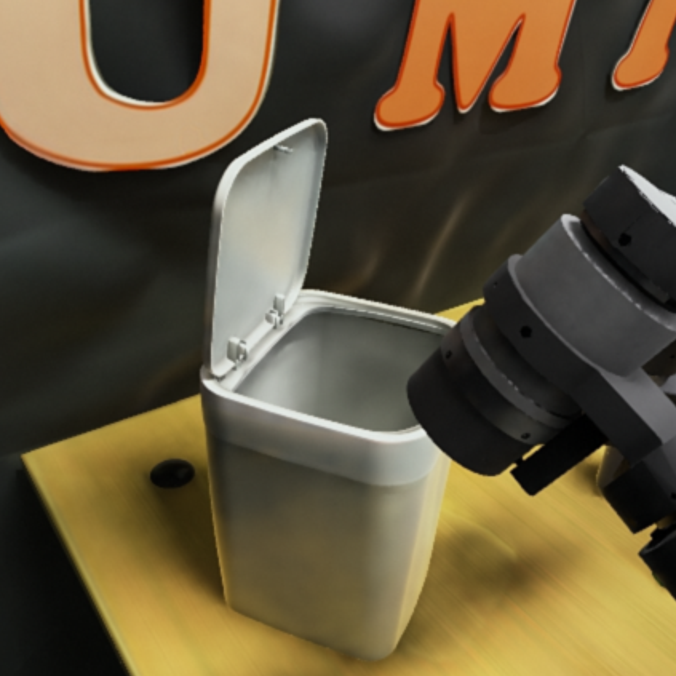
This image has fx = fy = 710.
Q: How far is point (493, 614) from where the picture was taken?
A: Measured from the camera, point (493, 614) is 77.1 centimetres away.
Q: What depth would a depth sensor at the camera report for the white garbage bin at (277, 384)?
A: From the viewpoint of this photo, the white garbage bin at (277, 384) is 80.9 centimetres away.
Q: Check the photo: how much farther is point (104, 339) than point (371, 654)?
A: Behind point (371, 654), at a greater camera distance, sits point (104, 339), by 23.4 centimetres.
Q: Now find how far point (433, 125) is from the white garbage bin at (277, 384).
A: The white garbage bin at (277, 384) and point (433, 125) sit about 44.0 centimetres from each other.
Q: How much distance separates the camera from point (433, 125)?
A: From the lens, point (433, 125) is about 99.4 centimetres away.
Q: Give me the depth of point (489, 42).
A: The depth at point (489, 42) is 95.4 centimetres.
Q: Please determine how far apart point (489, 42) and point (371, 654) are.
A: The distance separating point (489, 42) and point (371, 654) is roughly 76.5 centimetres.
